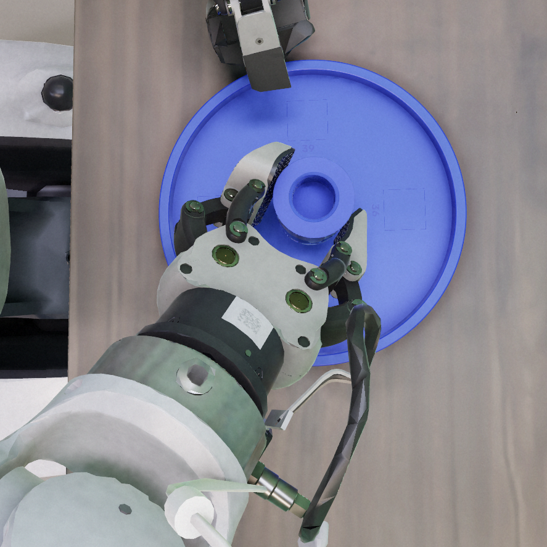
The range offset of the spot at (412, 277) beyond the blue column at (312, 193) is 0.070 metres.
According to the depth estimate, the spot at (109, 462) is 0.251 metres from the camera.
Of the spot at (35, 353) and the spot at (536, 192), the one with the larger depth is the spot at (35, 353).
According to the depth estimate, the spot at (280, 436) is 0.452 metres from the camera.
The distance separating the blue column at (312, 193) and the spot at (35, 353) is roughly 0.650 metres.
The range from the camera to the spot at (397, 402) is 0.447 metres.
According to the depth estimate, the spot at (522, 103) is 0.439 metres from the camera.
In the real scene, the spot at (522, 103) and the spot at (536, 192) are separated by 0.061 metres, point to point.
